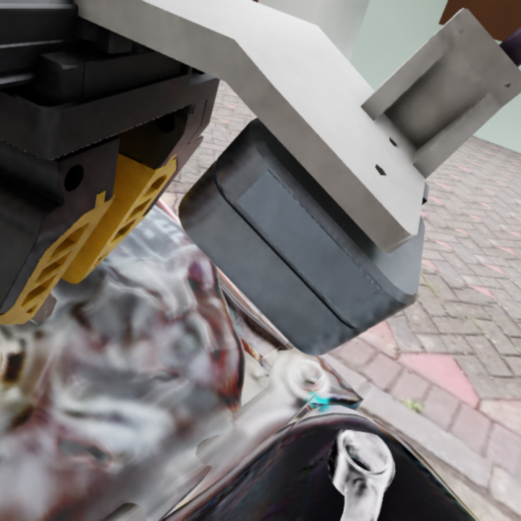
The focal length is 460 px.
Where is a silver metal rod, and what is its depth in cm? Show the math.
Position in the image: (373, 455)
Opposite edges: (328, 475), (394, 475)
Size in pixels = 394 - 328 = 66 px
Actual size ≈ 2.5 cm
Depth = focal length * actual size / size in pixels = 460 * 2.5 / 66 = 17.4 cm
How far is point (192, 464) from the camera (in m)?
0.147
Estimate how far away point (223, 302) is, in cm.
19.7
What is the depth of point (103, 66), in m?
0.080
